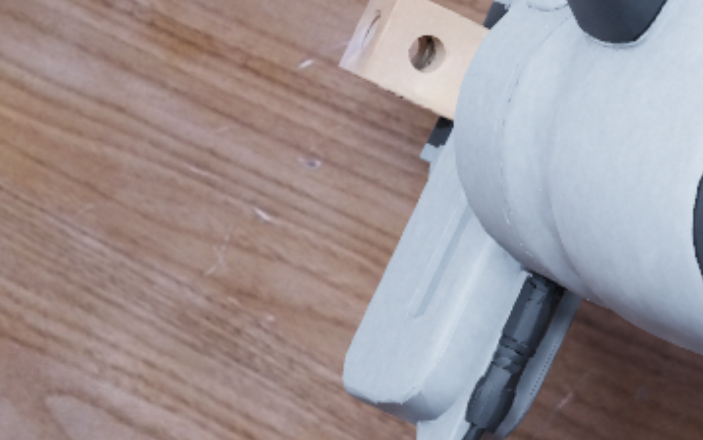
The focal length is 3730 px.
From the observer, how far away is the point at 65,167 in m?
1.299

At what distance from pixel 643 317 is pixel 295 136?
1.186 ft

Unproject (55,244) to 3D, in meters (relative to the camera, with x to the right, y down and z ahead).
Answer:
(-0.103, 0.009, 1.294)

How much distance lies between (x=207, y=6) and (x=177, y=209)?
7.2 centimetres

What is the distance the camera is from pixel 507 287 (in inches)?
40.66

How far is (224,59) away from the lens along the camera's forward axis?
50.28 inches

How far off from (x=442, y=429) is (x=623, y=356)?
0.157m

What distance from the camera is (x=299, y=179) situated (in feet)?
4.108

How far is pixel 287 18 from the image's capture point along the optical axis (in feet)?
4.161

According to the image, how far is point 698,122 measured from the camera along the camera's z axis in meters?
0.862

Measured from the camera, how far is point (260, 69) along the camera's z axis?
4.164 feet

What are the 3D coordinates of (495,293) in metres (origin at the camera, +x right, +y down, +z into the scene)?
(0.040, 0.020, 1.032)

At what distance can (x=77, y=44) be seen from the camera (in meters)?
1.308

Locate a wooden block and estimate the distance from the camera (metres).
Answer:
(395, 10), 1.114 metres
